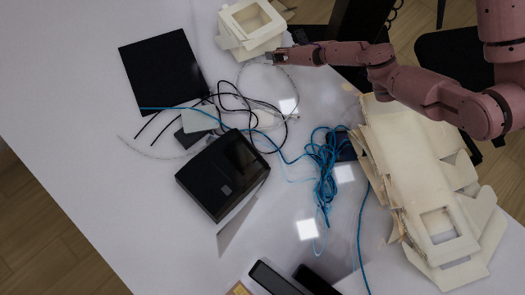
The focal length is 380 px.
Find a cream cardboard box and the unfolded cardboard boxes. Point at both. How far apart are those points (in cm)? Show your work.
Cream cardboard box: at (245, 39), depth ≈ 94.0 cm
Unfolded cardboard boxes: at (410, 140), depth ≈ 93.5 cm
Offset across the image ≈ 47.2 cm
Depth offset = 94.0 - 93.5 = 0.5 cm
Total distance = √(offset across the image² + depth offset²) = √(47.2² + 0.5²) = 47.2 cm
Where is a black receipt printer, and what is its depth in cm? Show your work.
Pixel: (224, 162)
Edges: (194, 201), (252, 145)
Apparent span = √((252 - 194)² + (201 - 145)²) = 81 px
Real span ≈ 17.7 cm
Distance = focal length × real span / apparent span = 380 × 17.7 / 81 = 83.0 cm
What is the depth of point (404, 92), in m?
0.62
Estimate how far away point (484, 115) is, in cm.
49.0
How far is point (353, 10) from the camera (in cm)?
114.8
